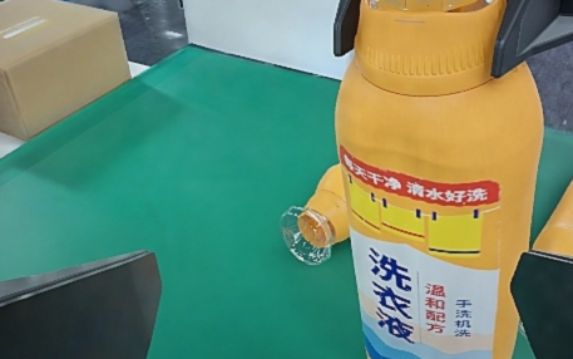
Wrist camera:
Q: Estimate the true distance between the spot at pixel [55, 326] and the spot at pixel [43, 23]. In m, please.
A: 0.887 m
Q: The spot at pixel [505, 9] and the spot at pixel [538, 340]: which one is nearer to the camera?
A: The spot at pixel [538, 340]
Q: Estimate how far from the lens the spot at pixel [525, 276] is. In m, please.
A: 0.113 m
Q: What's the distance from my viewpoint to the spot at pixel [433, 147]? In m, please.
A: 0.199 m
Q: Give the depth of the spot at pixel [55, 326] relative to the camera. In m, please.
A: 0.071 m
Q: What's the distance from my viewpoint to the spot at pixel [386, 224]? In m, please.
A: 0.243 m
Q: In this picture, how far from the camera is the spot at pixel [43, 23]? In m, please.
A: 0.853 m
